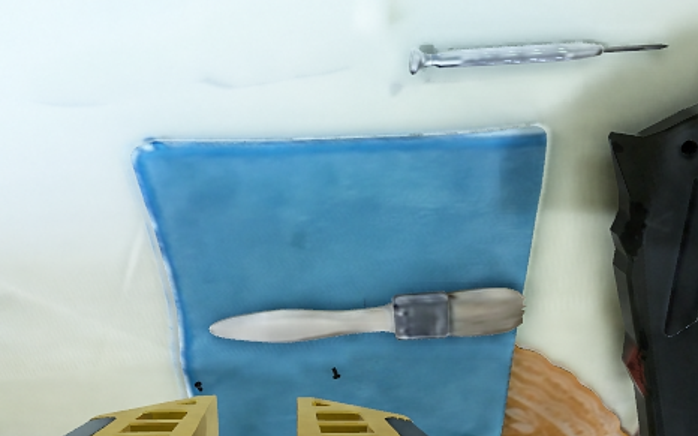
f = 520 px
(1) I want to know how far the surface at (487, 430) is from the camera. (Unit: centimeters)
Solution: 30.0 centimeters.
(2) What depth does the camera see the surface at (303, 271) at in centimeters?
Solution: 26.8 centimeters.
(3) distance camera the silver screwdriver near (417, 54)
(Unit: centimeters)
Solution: 23.1 centimeters.
